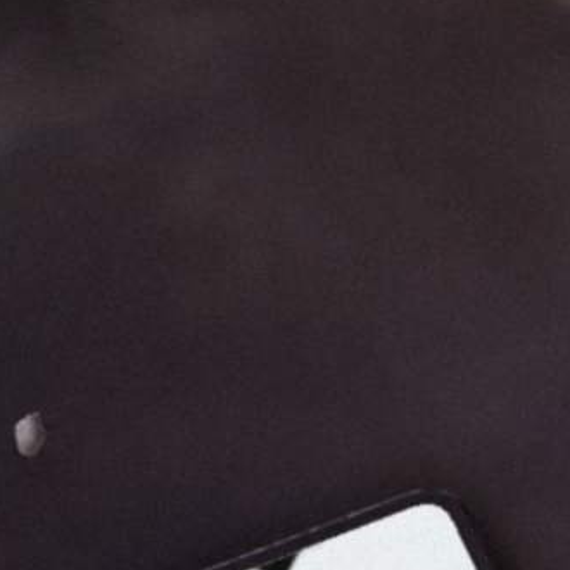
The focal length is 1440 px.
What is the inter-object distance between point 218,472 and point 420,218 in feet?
0.256

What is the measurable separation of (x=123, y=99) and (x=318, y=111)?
1.99 inches

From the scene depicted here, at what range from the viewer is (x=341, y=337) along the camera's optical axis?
1.032ft

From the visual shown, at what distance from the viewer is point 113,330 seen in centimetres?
32.3

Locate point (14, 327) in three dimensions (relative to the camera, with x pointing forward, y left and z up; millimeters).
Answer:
(327, 61, -10)

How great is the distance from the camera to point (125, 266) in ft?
1.095

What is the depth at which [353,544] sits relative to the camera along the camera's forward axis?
0.272 metres

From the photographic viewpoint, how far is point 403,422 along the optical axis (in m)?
0.300

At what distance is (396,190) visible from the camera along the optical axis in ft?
1.108

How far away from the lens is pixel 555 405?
0.297 meters

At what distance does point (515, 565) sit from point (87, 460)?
9.2cm

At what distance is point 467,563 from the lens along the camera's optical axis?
0.876 feet

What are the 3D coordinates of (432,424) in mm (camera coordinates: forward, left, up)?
(298, -31, -29)

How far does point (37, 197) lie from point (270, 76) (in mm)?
66

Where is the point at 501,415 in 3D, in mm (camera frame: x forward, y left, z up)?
(298, -45, -27)

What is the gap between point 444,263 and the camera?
1.060ft
